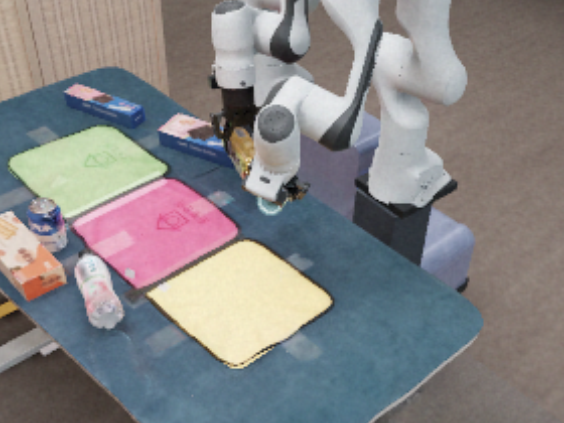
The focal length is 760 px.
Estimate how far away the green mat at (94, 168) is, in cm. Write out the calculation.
Physical size ≈ 36.7 cm
Edges: (10, 172), (170, 166)
Size in pixels = √((170 - 10)² + (172 - 166)²) = 160 px
Depth = focal length × physical size / size in pixels = 760 × 36.7 / 160 = 174.3 cm
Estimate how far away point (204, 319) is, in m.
1.541
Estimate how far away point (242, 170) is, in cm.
177.3
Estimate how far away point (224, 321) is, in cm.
154.4
